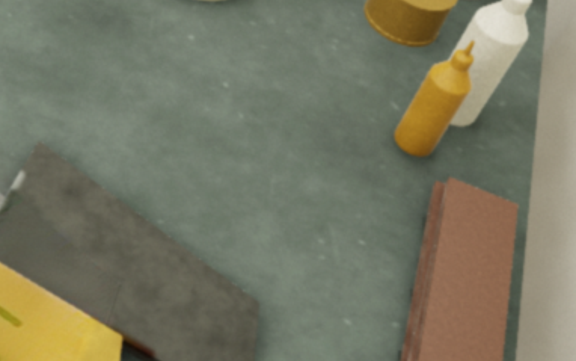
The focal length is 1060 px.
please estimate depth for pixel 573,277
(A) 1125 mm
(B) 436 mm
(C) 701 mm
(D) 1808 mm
A
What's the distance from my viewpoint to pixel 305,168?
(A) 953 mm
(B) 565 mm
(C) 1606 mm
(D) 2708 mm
A
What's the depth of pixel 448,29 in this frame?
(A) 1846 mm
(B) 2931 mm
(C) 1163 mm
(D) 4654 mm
C
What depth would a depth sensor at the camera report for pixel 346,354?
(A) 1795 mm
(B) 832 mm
B
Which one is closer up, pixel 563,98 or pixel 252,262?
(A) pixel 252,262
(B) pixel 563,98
A
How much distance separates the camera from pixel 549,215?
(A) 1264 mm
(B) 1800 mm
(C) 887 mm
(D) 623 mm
A
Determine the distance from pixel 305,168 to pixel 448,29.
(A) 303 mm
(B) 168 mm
A
